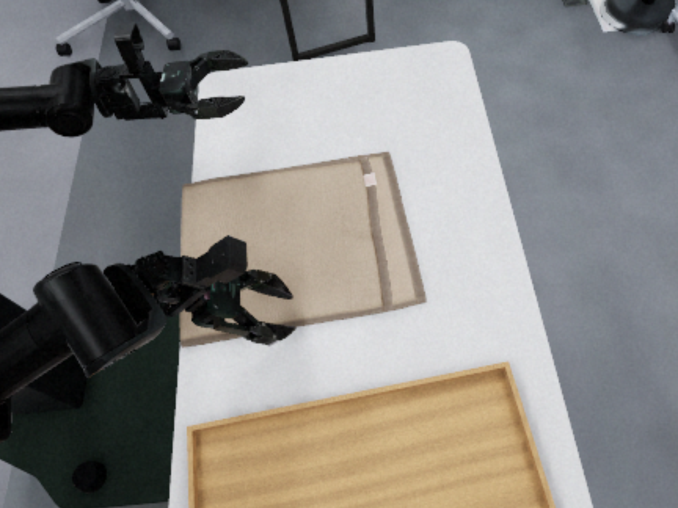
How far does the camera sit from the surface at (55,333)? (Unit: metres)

0.66m

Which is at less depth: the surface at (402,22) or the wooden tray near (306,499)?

the wooden tray near (306,499)

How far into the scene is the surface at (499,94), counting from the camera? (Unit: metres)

2.18m

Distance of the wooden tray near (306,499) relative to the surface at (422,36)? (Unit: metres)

2.07m

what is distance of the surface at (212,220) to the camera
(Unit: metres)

1.07m

